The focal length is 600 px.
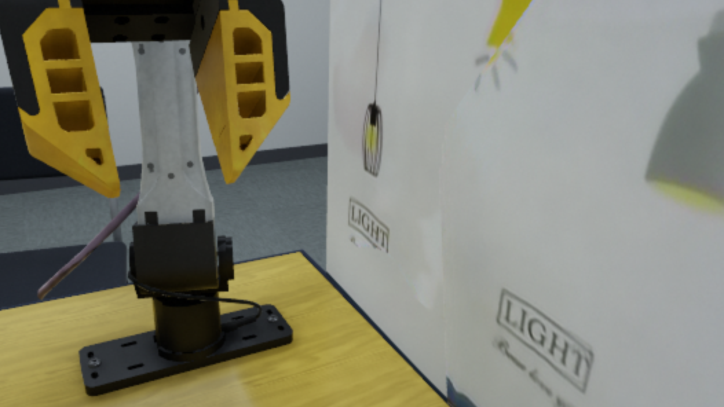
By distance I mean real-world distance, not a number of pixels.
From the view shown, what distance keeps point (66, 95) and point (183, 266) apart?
336 mm

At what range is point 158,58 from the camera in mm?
501

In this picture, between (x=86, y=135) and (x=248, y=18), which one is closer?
(x=86, y=135)

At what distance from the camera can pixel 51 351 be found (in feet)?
1.969

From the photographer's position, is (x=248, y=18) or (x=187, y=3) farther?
(x=187, y=3)

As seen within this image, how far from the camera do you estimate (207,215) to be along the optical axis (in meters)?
0.526

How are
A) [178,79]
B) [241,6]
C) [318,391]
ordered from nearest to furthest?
[241,6], [178,79], [318,391]

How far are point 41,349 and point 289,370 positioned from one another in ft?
0.818

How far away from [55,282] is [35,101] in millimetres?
402

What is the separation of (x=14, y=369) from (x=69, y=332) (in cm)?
6.8

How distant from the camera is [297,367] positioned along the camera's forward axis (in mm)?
587

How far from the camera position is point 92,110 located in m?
0.207

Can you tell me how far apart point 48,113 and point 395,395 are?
1.411ft

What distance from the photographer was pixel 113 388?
1.791 feet

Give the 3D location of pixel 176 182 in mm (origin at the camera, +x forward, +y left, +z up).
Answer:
(516, 158, 18)

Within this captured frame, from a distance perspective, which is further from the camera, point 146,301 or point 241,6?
point 146,301

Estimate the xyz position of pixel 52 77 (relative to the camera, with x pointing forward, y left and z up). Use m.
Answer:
(0.206, 0.104, 0.042)

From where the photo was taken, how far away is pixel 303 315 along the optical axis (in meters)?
0.675

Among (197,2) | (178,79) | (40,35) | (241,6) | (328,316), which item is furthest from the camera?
(328,316)

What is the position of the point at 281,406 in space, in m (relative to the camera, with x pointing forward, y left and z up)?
(0.535, 0.072, -0.181)

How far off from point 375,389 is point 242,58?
40.6 cm

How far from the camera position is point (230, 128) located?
230 mm

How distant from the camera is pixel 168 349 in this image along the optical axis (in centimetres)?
57.6
